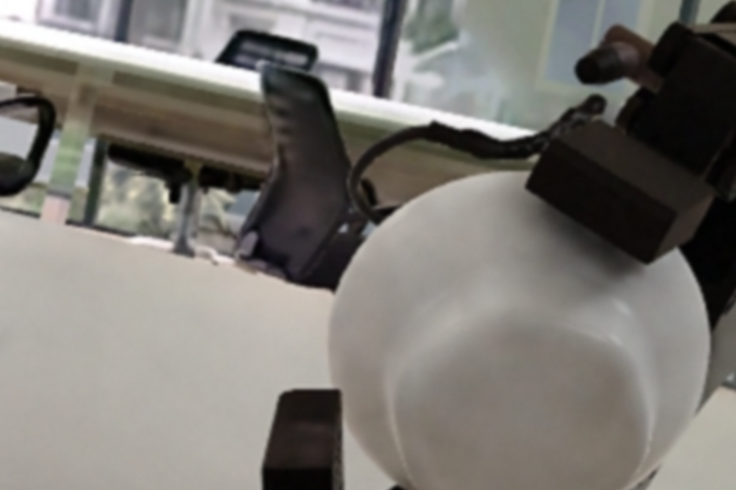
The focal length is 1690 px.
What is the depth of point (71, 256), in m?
1.355
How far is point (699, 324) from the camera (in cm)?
21.8
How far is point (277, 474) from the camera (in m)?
0.181
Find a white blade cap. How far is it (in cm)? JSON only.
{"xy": [448, 380], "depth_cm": 20.3}
